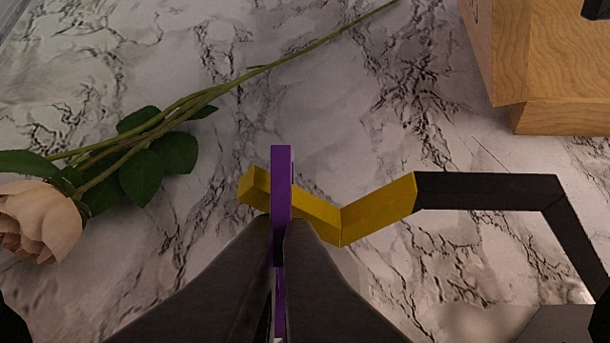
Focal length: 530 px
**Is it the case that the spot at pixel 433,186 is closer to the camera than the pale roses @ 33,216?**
yes

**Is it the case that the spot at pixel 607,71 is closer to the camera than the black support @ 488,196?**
no

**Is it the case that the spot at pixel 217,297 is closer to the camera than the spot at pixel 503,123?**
yes

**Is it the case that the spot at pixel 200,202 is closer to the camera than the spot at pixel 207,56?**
yes

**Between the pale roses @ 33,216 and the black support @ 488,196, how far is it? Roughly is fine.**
0.26 m

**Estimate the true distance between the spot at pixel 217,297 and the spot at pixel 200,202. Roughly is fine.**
0.31 m

